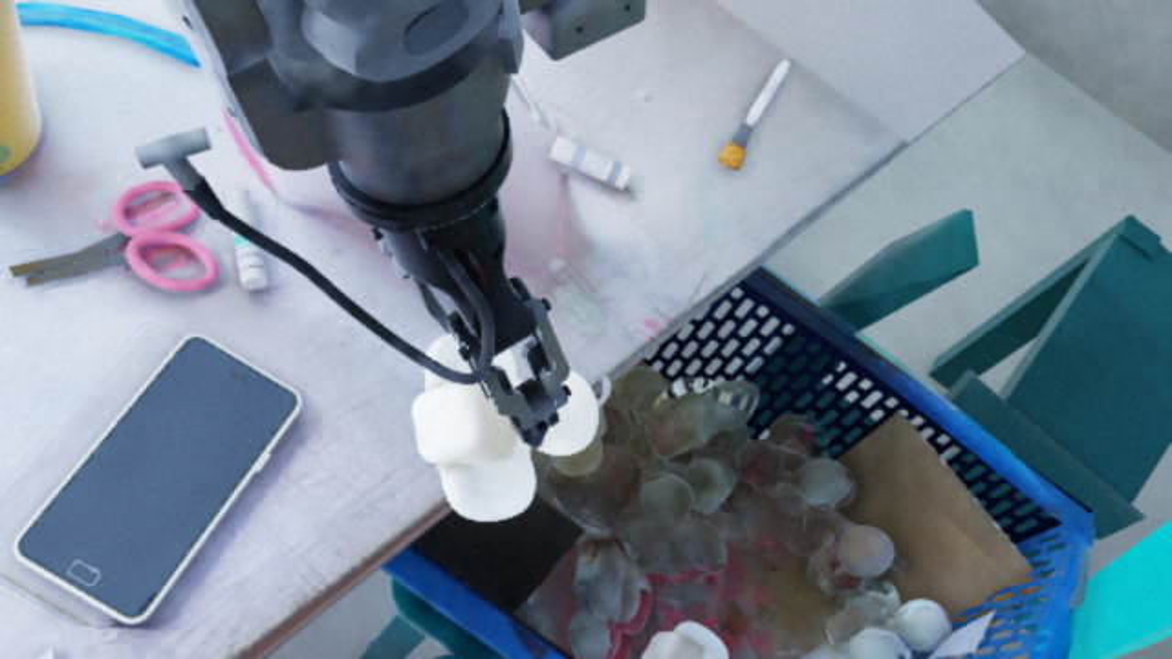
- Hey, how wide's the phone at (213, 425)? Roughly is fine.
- 0.08 metres
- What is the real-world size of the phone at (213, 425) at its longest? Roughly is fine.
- 0.16 metres
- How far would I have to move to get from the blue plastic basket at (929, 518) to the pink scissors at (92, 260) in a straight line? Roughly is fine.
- 0.72 metres
